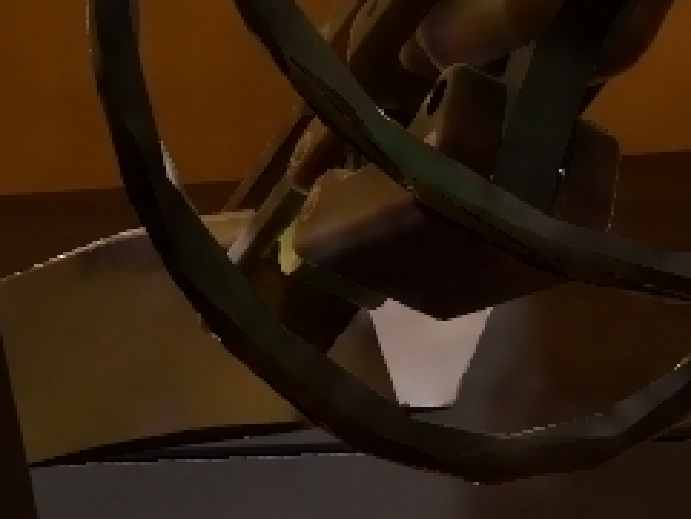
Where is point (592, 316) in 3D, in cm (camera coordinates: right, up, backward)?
(4.9, -1.1, -71.8)

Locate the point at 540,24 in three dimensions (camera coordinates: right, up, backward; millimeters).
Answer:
(27, 32, -501)

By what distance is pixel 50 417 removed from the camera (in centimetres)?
63.2

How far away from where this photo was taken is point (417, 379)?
2.256 ft

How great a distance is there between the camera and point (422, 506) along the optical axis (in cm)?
63.7

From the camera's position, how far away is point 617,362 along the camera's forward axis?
690mm

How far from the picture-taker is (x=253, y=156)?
3.192 feet

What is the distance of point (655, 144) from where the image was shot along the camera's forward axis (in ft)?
3.060

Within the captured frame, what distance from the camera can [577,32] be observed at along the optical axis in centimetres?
50.4

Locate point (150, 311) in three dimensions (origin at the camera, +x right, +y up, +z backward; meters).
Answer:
(-0.033, -0.009, -0.617)

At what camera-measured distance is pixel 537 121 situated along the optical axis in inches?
19.69

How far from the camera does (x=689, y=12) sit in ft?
3.009
